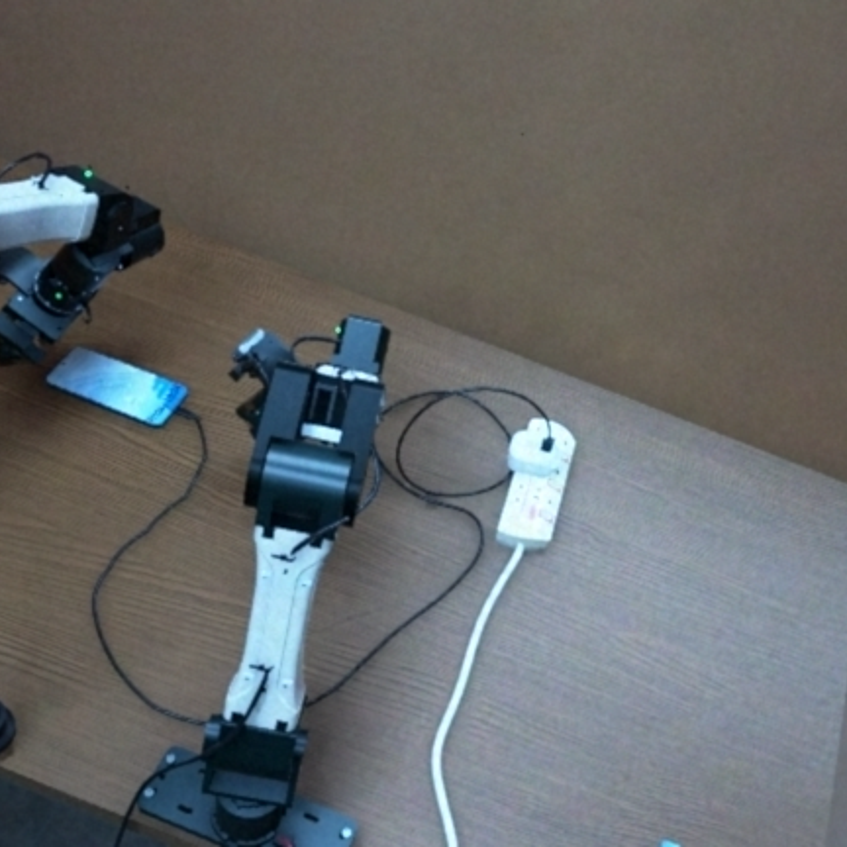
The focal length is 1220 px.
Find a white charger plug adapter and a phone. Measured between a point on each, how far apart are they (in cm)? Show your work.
White charger plug adapter: at (528, 459), depth ~ 151.5 cm
Phone: at (140, 398), depth ~ 150.3 cm
Offset across the image ~ 48.6 cm
Depth offset = 151.5 - 150.3 = 1.2 cm
Distance = sqrt(offset across the image**2 + depth offset**2) = sqrt(48.6**2 + 1.2**2) = 48.6 cm
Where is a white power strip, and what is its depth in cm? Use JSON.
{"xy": [538, 522], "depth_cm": 148.5}
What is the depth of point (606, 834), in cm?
125.2
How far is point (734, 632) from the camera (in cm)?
147.1
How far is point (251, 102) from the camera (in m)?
1.59
